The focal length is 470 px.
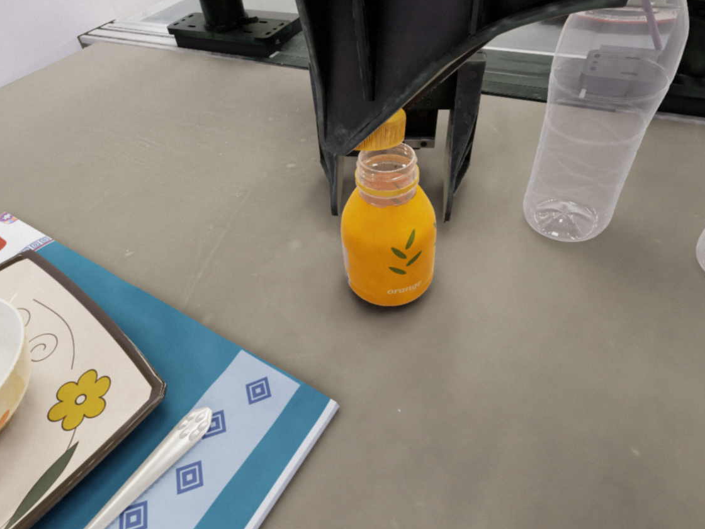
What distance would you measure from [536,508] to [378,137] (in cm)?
20.0

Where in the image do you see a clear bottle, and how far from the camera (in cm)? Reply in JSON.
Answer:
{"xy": [585, 92], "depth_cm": 28.2}

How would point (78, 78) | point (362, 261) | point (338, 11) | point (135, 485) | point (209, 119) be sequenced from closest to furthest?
point (338, 11), point (135, 485), point (362, 261), point (209, 119), point (78, 78)

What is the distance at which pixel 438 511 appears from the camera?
243 millimetres

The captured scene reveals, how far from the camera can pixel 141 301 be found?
0.350 metres

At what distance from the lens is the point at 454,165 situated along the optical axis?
14.49 inches

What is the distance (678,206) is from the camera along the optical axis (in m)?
0.390

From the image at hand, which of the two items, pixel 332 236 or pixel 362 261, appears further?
pixel 332 236

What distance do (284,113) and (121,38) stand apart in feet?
1.490

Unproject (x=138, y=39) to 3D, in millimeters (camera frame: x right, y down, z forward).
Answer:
(-369, -387, 778)

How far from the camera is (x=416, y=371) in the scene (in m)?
0.300

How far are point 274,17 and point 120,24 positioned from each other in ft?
1.094

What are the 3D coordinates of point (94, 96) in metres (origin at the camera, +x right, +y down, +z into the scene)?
(-0.361, -0.236, 0.633)

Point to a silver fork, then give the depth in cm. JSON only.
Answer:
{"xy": [195, 420], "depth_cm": 27.7}

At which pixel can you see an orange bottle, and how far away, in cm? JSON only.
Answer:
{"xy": [389, 254], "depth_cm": 29.4}

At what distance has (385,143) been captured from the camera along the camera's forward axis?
0.206m

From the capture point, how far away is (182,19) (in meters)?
0.738

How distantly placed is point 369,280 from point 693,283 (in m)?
0.227

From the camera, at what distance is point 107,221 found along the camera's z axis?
0.431 m

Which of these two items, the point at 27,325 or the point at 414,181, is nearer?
the point at 414,181
